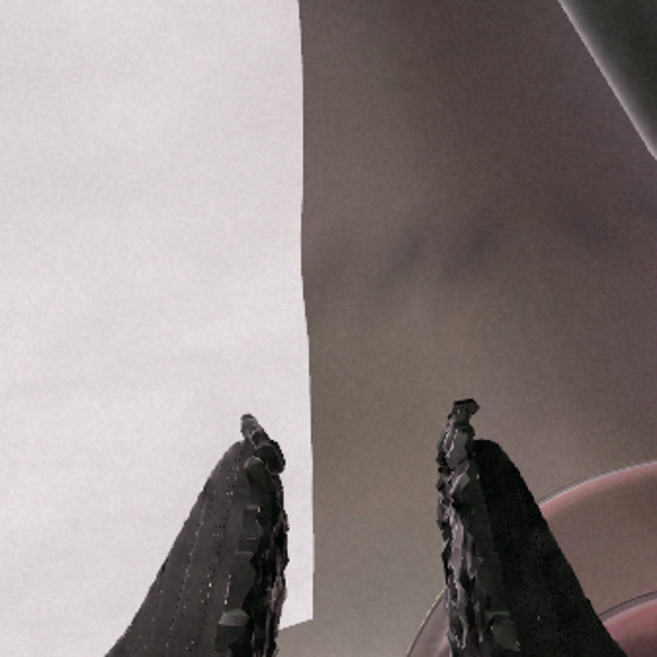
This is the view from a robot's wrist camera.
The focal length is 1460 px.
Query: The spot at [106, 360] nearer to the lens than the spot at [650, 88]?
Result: No.
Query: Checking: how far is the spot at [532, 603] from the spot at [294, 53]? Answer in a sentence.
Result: As the crow flies, the spot at [532, 603] to the spot at [294, 53] is 5.1cm.
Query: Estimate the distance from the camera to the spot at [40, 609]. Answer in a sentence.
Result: Relative to the camera, the spot at [40, 609] sits at a depth of 17.4cm.
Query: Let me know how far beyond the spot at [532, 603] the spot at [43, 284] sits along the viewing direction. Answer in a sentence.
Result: Along the optical axis, the spot at [43, 284] is offset behind the spot at [532, 603] by 3.2cm.
